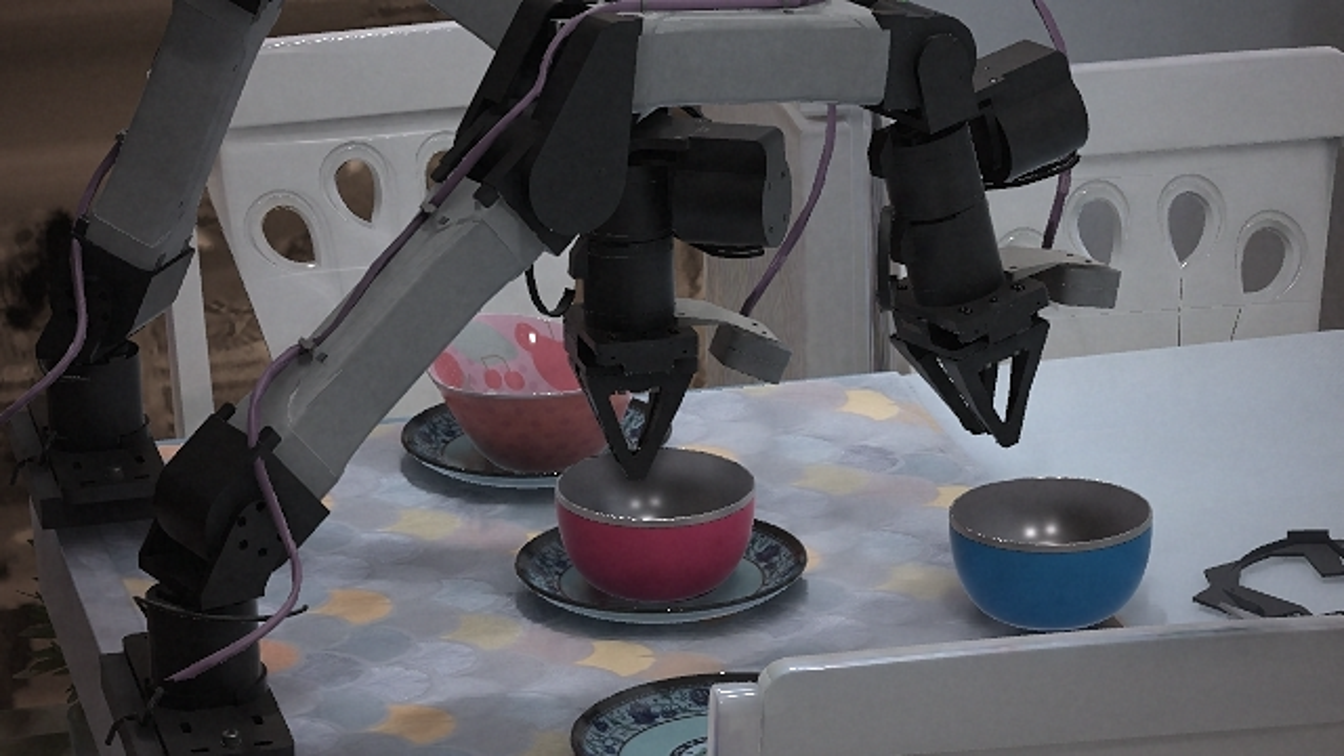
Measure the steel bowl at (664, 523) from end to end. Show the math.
Physical span ≈ 11.7 cm
Endpoints: (558, 525), (751, 525)
Apparent span = 751 - 558 = 193 px
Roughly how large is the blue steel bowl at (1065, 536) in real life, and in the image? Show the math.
Physical span ≈ 11.8 cm
Endpoints: (951, 553), (1150, 553)
Apparent span = 1150 - 951 = 199 px
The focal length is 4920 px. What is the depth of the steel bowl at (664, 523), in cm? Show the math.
Distance from the camera = focal length · physical span / apparent span = 4920 · 11.7 / 193 = 298.3 cm
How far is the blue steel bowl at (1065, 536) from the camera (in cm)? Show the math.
Distance from the camera = focal length · physical span / apparent span = 4920 · 11.8 / 199 = 291.7 cm
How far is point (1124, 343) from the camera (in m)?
3.583
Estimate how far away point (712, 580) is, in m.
2.989
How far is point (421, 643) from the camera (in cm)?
295.5
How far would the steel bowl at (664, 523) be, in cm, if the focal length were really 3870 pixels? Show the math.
Distance from the camera = focal length · physical span / apparent span = 3870 · 11.7 / 193 = 234.6 cm
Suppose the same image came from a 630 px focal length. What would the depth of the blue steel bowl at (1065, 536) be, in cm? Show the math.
Distance from the camera = focal length · physical span / apparent span = 630 · 11.8 / 199 = 37.4 cm
